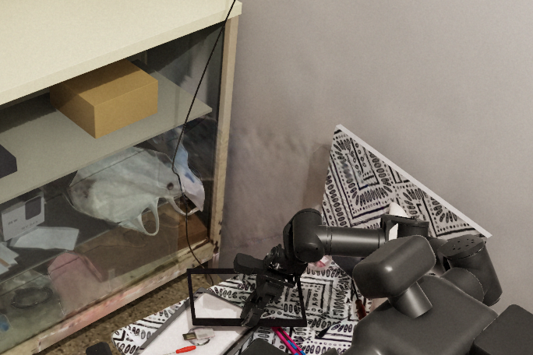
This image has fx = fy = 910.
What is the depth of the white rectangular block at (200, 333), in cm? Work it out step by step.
Physical span ≈ 8.4 cm
Endpoints: (183, 336), (213, 331)
Span in pixels = sqrt((213 - 183)^2 + (336 - 331)^2) = 30 px
Distance = focal length * physical span / span in pixels = 910 * 8.4 / 30 = 254.8 cm
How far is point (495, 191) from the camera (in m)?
2.28
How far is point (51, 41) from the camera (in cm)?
261.3
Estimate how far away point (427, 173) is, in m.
2.46
